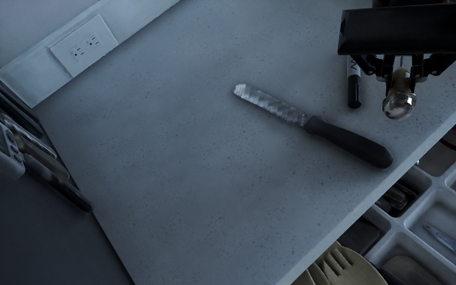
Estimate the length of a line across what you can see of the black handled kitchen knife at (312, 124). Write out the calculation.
True size: about 3.2 cm
Edge pixels: (308, 133), (318, 115)
Apparent size = sqrt((318 - 308)^2 + (133 - 115)^2) = 21 px
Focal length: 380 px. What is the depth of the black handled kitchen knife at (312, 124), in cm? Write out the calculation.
Depth = focal length * true size / apparent size = 380 * 3.2 / 21 = 57.9 cm
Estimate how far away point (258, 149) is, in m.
0.581
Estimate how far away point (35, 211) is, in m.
0.406
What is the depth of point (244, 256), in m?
0.492
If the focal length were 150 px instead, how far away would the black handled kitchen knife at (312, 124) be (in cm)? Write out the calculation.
Depth = focal length * true size / apparent size = 150 * 3.2 / 21 = 22.9 cm
